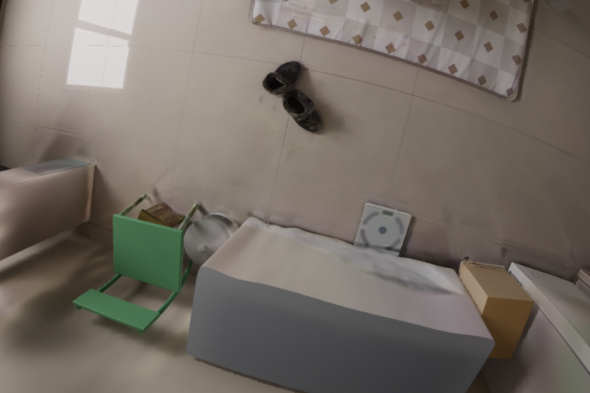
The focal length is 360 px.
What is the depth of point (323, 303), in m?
1.24
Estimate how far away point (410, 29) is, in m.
1.49
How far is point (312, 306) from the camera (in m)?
1.26
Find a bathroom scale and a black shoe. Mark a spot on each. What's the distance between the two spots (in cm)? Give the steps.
Bathroom scale: at (388, 238), depth ≈ 179.9 cm
Black shoe: at (299, 106), depth ≈ 175.6 cm
Gap across the image ≈ 83.6 cm
Depth gap = 179.9 - 175.6 = 4.3 cm
Total distance = √(gap across the image² + depth gap²) = √(83.6² + 4.3²) = 83.7 cm
